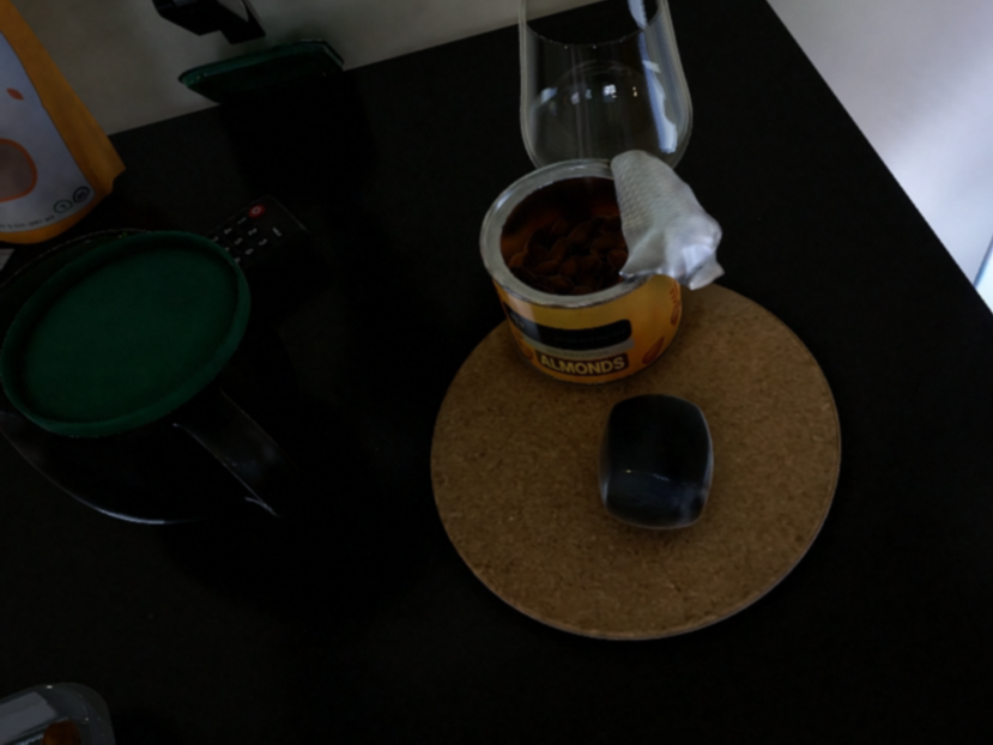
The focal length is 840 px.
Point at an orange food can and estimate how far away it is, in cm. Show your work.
Pixel: (575, 332)
Endpoints: (503, 305), (716, 221)
Apparent size = √((716 - 503)² + (305 - 221)²) = 229 px
Physical size ≈ 10.2 cm
Depth = focal length · physical size / apparent size = 840 · 10.2 / 229 = 37.4 cm
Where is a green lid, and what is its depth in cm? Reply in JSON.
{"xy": [111, 379], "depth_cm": 29.5}
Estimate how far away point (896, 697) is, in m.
0.315
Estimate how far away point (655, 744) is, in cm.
31.4
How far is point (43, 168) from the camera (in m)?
0.477
